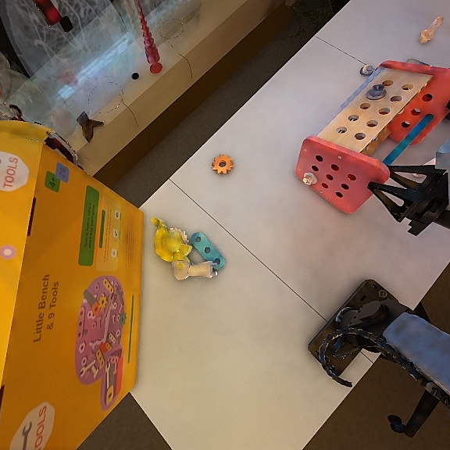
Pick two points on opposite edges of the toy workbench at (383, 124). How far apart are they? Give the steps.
Actual span ≈ 15.2 cm
Edges: (352, 93), (406, 147)
Span in the image = √((406 - 352)² + (147 - 93)²) = 76 px
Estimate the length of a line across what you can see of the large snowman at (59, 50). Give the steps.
Actual span ≈ 42.9 cm
Edges: (25, 69), (121, 18)
Span in the image = √((121 - 25)² + (69 - 18)²) = 109 px
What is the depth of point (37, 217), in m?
0.263
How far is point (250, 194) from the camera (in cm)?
54.7
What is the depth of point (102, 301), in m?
0.376
